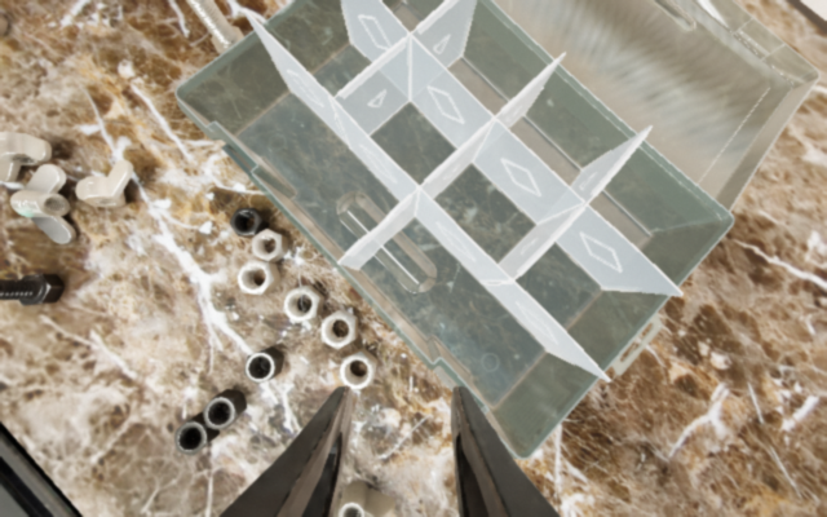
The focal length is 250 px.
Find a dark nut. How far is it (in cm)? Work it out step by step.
Pixel: (216, 412)
Endpoints: (213, 397), (236, 420)
Size in the image = √((236 − 213)² + (420 − 397)²) = 33 px
Physical size ≈ 2.2 cm
Distance = focal length × physical size ÷ size in the image = 250 × 2.2 ÷ 33 = 16.7 cm
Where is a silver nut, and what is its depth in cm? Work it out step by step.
Pixel: (346, 317)
Endpoints: (321, 339), (357, 318)
Size in the image = √((357 − 321)² + (339 − 318)²) = 42 px
Physical size ≈ 2.8 cm
Distance = focal length × physical size ÷ size in the image = 250 × 2.8 ÷ 42 = 16.7 cm
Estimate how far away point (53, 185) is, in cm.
17.5
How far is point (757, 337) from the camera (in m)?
0.194
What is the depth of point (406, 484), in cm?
17.4
